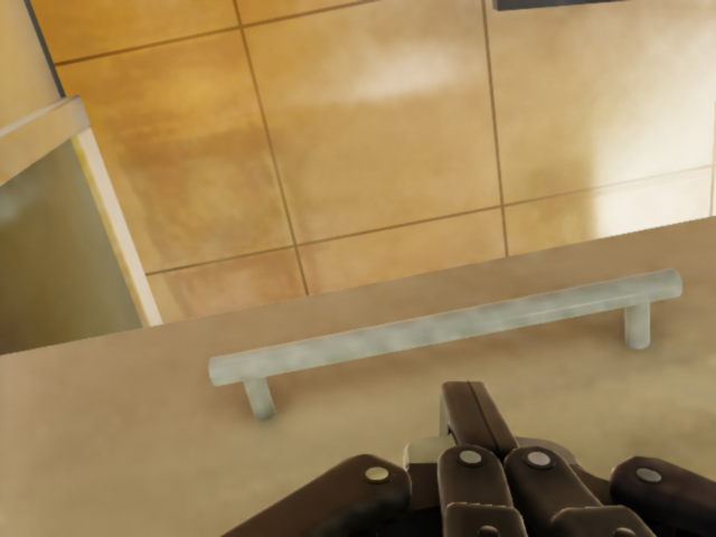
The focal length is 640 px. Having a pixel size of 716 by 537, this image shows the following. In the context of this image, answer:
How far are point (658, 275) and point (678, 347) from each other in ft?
0.11

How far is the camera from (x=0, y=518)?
0.25 metres

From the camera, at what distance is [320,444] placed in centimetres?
25.5

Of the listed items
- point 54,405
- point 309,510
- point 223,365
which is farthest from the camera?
point 54,405

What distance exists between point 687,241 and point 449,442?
0.27m

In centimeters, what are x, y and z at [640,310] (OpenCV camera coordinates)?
(11.5, 1.7, 26.2)

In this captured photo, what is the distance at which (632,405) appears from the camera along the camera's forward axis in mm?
241

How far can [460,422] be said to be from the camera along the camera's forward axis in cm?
14.0

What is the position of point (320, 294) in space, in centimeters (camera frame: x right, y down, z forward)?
(-2.2, 1.5, 37.1)

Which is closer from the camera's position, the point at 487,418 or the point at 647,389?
the point at 487,418

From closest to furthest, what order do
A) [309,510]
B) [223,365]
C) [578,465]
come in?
[309,510], [578,465], [223,365]

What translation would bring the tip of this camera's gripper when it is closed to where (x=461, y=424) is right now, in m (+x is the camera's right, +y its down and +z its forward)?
(-0.004, -0.005, -0.028)

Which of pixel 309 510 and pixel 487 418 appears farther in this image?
pixel 487 418

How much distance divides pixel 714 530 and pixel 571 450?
125 millimetres

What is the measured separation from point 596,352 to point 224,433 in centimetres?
16.2

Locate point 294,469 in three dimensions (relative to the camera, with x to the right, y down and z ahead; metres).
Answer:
(-0.024, 0.077, 0.245)

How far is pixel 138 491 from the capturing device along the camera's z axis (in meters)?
0.25

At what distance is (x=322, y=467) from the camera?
24.3cm

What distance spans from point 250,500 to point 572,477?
150 millimetres

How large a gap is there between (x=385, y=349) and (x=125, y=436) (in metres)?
0.12

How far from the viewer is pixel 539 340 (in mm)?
289

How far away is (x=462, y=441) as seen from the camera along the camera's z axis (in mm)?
134

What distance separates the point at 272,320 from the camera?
1.164 ft

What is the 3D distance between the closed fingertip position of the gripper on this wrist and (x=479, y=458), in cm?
4.8

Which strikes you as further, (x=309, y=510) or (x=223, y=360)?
(x=223, y=360)

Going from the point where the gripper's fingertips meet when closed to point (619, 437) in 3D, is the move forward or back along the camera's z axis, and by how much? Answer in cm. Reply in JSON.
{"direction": "forward", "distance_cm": 6.0}

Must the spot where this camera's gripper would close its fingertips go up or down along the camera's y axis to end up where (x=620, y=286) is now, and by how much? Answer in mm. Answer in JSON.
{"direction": "up", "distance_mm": 31}
